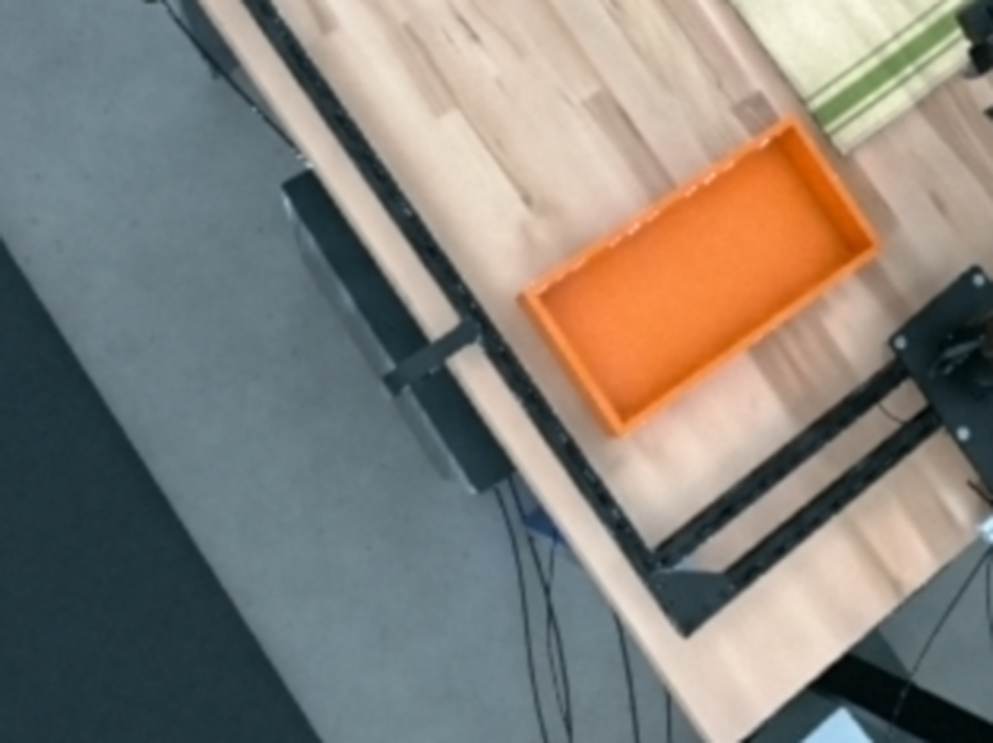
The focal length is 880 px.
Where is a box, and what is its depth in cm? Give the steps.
Location: (738, 251)
Edge pixels: (654, 205), (748, 347)
Span in the image = √((748 - 654)² + (347 - 205)²) = 170 px
Real span ≈ 15.2 cm
Depth = focal length × real span / span in the image = 880 × 15.2 / 170 = 78.7 cm
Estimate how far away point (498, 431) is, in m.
0.79
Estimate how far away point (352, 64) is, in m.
0.80
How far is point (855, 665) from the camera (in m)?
1.48
